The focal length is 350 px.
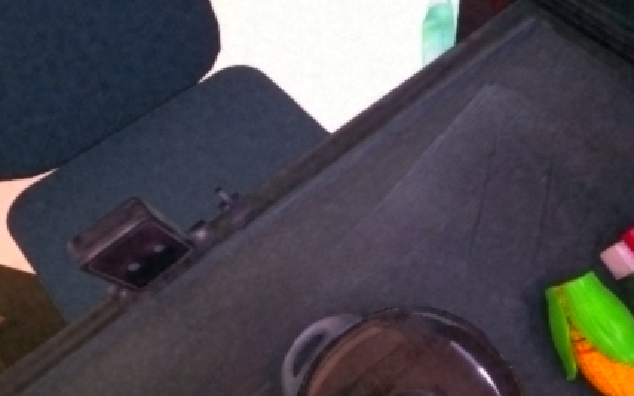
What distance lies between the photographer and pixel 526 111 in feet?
0.934

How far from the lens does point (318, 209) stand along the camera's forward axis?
284 mm

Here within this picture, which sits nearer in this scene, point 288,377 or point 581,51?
point 288,377

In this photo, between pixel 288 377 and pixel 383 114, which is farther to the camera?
pixel 383 114

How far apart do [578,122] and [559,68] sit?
6.3 cm

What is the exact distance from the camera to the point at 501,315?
0.210 m

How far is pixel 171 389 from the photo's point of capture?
9.63 inches

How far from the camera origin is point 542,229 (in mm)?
231

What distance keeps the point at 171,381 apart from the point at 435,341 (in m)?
0.182

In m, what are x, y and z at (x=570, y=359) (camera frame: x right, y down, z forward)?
(0.149, 0.095, 0.165)

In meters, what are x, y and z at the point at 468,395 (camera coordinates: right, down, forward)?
(0.068, 0.091, 0.138)

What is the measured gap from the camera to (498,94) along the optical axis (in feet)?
0.985

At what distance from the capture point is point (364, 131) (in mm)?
313

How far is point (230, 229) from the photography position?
0.294m

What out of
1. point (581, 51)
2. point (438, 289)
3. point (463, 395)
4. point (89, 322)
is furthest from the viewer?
point (581, 51)

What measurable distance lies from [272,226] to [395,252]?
97 millimetres

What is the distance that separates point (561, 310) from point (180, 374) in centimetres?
24.8
